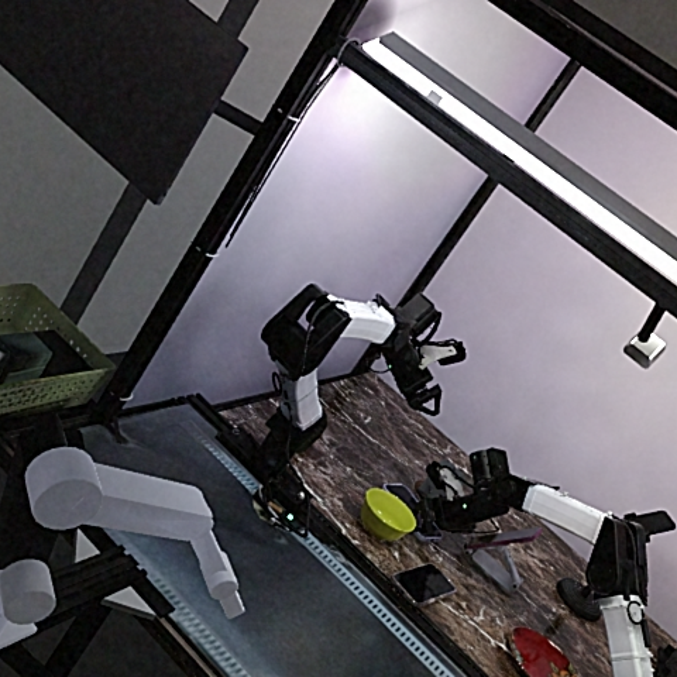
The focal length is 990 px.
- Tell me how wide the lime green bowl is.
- 0.11 metres
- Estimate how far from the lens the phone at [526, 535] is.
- 1.97 metres
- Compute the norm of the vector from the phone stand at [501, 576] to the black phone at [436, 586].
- 0.24 metres
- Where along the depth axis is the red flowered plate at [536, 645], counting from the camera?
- 1.88 metres
